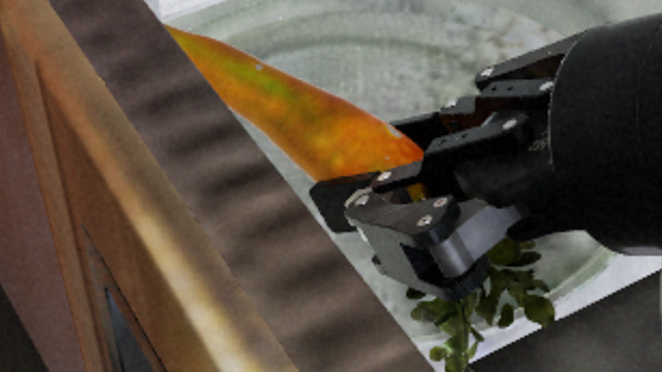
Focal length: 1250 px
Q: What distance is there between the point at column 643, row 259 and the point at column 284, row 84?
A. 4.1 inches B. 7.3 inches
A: B
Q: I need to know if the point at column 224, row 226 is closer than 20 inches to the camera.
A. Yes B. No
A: A
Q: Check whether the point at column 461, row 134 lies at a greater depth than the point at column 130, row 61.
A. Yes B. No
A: A
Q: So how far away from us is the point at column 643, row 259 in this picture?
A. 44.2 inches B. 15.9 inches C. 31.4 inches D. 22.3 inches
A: D
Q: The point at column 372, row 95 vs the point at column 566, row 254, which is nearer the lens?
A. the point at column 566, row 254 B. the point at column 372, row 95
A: A
